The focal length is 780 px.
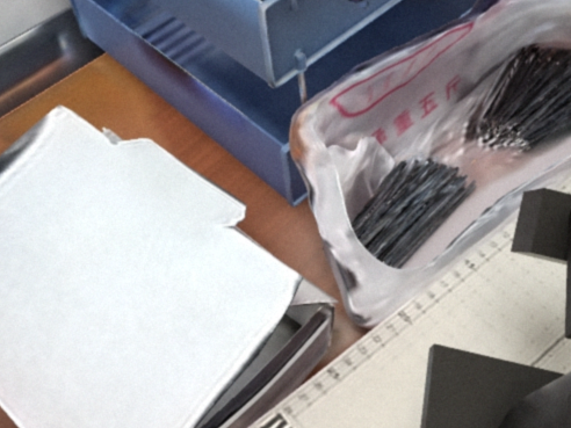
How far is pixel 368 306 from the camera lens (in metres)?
0.440

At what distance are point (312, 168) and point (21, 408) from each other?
0.647ft

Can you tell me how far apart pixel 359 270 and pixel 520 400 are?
0.601 feet

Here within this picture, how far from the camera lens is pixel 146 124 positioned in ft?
1.918

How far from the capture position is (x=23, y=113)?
1.974 feet

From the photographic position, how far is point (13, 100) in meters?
0.657

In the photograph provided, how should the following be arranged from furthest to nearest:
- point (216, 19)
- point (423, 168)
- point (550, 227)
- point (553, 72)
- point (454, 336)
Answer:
point (553, 72) > point (423, 168) > point (216, 19) > point (454, 336) > point (550, 227)

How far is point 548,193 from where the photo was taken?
283 mm

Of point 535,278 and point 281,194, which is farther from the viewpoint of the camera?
point 281,194

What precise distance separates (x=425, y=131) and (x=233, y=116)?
137 mm

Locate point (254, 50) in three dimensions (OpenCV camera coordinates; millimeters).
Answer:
(-17, -90, 432)

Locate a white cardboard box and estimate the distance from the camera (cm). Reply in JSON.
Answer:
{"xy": [172, 323], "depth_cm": 39.7}

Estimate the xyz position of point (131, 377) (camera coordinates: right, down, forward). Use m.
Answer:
(-0.076, 0.081, 0.389)

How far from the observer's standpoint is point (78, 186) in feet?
1.468

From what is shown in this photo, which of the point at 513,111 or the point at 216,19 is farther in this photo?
the point at 513,111

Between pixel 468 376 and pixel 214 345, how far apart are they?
0.157m

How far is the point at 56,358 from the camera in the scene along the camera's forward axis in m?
0.403

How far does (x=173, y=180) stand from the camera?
0.443 meters
